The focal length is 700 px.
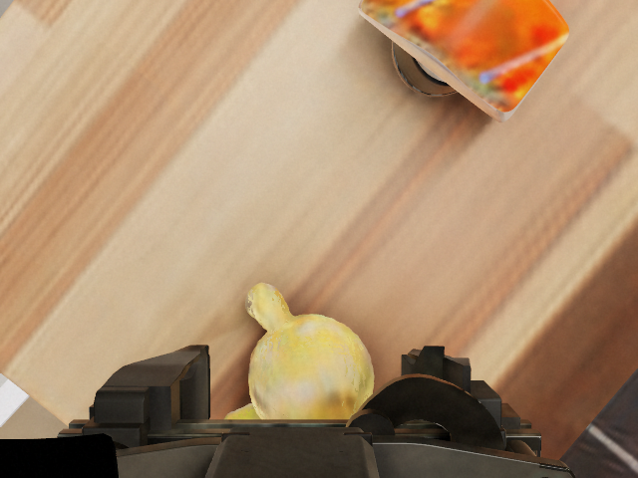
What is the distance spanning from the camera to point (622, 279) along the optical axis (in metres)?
0.245

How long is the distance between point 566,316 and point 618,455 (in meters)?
0.049

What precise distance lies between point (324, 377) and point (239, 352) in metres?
0.048

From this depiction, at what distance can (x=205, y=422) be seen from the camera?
15.1 cm

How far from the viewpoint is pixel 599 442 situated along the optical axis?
23.5cm

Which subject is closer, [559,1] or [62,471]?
[62,471]

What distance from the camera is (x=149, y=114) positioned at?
0.241 m

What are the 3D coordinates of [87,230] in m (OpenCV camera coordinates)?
(-0.081, -0.003, 0.244)

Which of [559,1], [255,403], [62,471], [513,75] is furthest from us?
[559,1]

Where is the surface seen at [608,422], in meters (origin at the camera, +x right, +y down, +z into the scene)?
(0.098, 0.062, 0.238)

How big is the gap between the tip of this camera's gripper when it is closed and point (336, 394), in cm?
1.9

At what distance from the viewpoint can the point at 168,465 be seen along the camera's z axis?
4.98 inches

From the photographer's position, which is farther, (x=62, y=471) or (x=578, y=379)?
(x=578, y=379)

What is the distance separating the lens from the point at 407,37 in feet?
0.634

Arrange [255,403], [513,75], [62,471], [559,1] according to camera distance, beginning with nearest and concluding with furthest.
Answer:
[62,471], [513,75], [255,403], [559,1]

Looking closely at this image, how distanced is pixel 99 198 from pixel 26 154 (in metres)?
0.029

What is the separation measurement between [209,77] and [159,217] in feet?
0.169

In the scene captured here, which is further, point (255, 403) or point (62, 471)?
point (255, 403)

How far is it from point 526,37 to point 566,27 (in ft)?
0.040

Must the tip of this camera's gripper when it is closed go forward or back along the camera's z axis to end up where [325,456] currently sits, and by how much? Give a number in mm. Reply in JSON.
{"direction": "back", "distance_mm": 77}

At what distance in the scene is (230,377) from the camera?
24.7 cm

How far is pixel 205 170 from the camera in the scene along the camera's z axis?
0.243 meters

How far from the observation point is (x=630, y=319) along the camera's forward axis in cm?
24.5

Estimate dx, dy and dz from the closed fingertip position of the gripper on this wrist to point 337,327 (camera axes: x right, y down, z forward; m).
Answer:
(0.009, -0.014, 0.028)

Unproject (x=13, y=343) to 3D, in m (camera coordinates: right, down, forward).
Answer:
(-0.107, 0.037, 0.246)

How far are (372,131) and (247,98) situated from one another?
4.4 cm

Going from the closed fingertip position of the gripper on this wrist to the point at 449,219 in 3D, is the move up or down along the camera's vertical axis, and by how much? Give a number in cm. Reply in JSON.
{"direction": "up", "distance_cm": 4.8}
